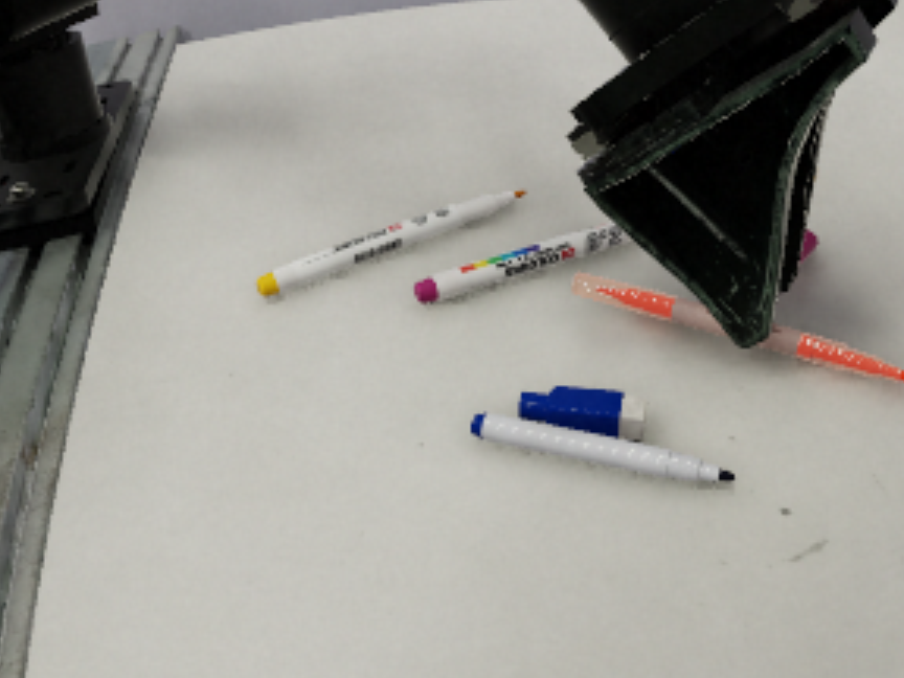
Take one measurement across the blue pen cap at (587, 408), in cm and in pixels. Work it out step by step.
Physical span: about 4.1 cm
Edges: (521, 395), (646, 420)
Apparent span = sqrt((646 - 521)^2 + (420 - 395)^2) = 127 px
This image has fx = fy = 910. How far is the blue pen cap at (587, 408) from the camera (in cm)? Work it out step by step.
Depth = focal length * physical span / apparent span = 910 * 4.1 / 127 = 29.4 cm
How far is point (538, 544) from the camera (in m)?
0.266
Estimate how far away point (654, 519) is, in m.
0.270
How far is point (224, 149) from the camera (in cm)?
49.4
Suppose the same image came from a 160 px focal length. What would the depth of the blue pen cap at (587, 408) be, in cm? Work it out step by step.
Depth = focal length * physical span / apparent span = 160 * 4.1 / 127 = 5.2 cm
